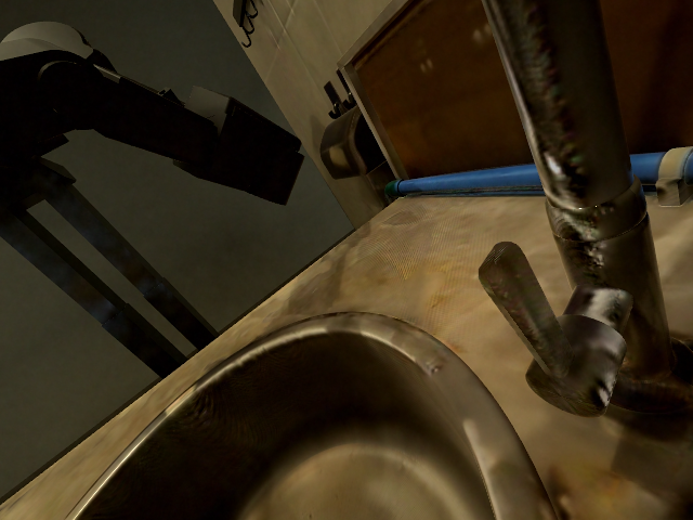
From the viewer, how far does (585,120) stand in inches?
3.19

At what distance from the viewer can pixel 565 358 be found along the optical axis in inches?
3.46

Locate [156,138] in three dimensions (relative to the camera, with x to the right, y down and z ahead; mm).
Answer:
(-196, -126, 313)

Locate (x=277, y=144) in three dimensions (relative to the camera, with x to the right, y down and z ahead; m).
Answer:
(-0.101, -0.168, 0.444)

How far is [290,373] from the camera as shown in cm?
35.3

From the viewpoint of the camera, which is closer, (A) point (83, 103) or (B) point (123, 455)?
(A) point (83, 103)

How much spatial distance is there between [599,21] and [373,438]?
1.223 feet

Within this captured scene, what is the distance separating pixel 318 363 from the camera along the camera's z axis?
1.110 ft

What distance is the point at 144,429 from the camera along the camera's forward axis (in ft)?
1.077

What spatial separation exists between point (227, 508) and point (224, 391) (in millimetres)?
135

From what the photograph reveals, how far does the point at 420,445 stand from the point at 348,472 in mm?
93

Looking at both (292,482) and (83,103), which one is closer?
(83,103)

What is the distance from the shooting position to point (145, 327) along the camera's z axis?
692mm

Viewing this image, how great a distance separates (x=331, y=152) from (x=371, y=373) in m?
0.435

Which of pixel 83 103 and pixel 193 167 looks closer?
pixel 83 103

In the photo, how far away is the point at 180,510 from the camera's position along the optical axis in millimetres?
327

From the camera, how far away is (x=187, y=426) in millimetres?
338
